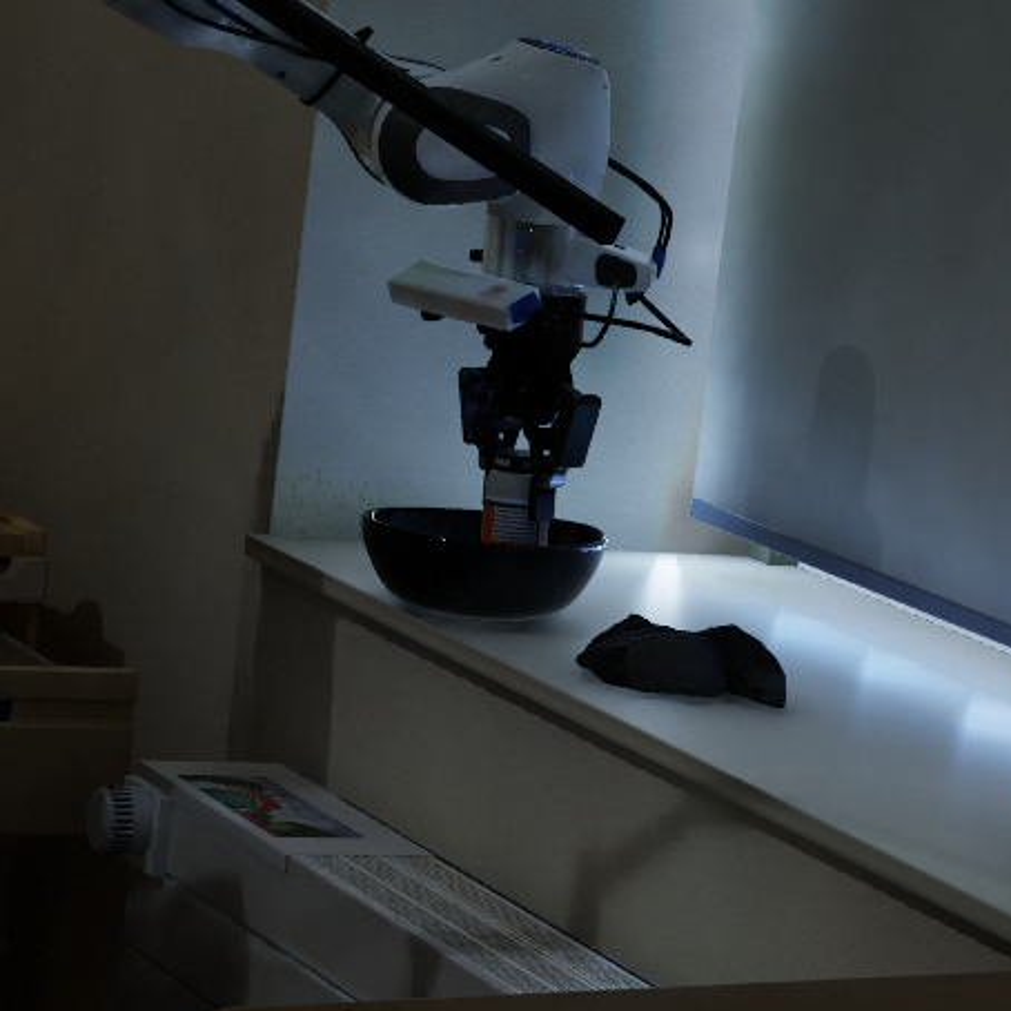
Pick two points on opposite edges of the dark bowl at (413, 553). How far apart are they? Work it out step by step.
Real span: about 16.9 cm
Edges: (367, 553), (591, 577)
Apparent span = sqrt((591 - 367)^2 + (577 - 553)^2) = 225 px
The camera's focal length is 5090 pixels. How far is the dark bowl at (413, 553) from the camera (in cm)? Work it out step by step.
Distance = focal length * real span / apparent span = 5090 * 16.9 / 225 = 382.3 cm
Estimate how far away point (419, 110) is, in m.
2.913
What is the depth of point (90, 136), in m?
4.482
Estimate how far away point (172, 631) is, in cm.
426.7
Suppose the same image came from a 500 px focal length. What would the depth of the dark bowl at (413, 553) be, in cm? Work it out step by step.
Distance = focal length * real span / apparent span = 500 * 16.9 / 225 = 37.6 cm
